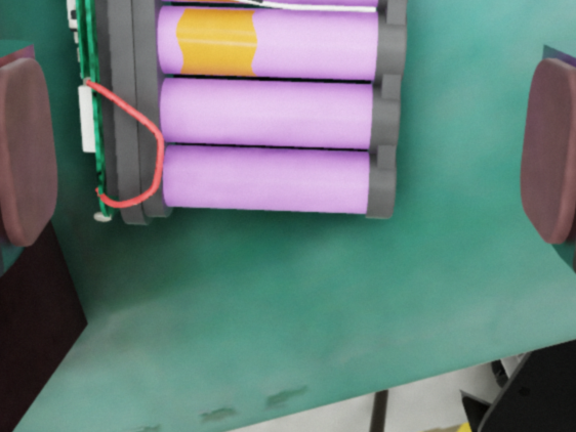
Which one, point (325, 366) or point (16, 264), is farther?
point (325, 366)

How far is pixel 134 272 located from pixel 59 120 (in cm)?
5.6

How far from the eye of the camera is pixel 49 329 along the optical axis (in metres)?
0.23

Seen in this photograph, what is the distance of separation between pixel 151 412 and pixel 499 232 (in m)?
0.14

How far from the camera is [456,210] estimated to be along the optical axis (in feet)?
0.78

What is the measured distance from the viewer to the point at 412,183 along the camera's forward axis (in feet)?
0.78

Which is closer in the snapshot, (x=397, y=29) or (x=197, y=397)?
(x=397, y=29)

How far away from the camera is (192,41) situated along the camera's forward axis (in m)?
0.21

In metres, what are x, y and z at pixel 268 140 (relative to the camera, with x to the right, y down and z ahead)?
(-0.006, -0.022, 0.217)

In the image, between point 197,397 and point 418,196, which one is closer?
point 418,196

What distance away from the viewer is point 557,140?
122 millimetres

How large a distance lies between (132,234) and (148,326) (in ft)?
0.11

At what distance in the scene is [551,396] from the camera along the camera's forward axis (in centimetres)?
82.6

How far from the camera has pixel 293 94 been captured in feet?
0.70

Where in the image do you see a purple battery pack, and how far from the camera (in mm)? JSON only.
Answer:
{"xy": [150, 124], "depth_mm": 205}

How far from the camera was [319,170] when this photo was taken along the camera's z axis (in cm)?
21.7

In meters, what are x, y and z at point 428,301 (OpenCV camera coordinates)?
(0.048, 0.029, 0.249)

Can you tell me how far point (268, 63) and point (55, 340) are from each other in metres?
0.11
